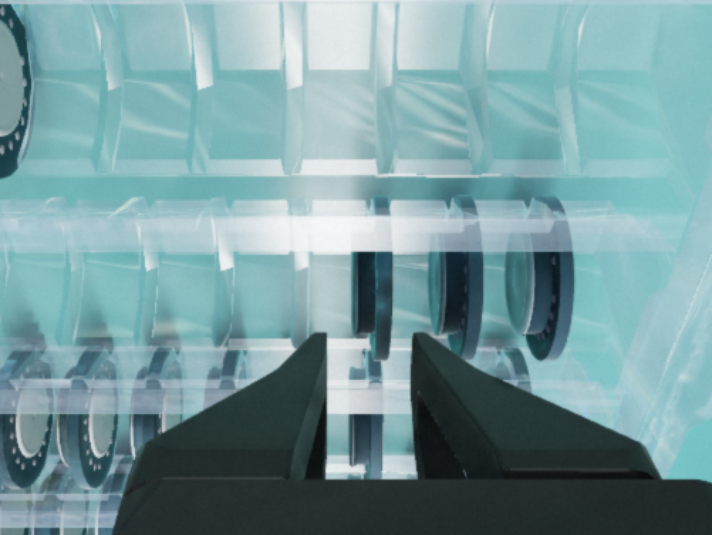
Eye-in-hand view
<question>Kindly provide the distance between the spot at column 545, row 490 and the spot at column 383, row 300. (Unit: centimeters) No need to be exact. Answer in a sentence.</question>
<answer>It comes to 9 centimeters.</answer>
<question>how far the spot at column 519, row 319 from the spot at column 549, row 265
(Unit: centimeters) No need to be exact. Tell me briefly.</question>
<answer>About 2 centimeters, straight-line.</answer>
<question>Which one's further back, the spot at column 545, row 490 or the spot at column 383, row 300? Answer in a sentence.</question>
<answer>The spot at column 383, row 300 sits farther back.</answer>
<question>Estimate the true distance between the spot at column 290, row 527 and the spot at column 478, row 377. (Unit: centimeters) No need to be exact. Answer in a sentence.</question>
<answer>The distance is about 5 centimeters.</answer>
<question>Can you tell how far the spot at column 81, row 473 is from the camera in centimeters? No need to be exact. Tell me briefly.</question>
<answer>Estimated at 22 centimeters.</answer>
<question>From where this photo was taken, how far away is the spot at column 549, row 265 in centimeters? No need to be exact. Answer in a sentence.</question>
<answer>I'd estimate 18 centimeters.</answer>
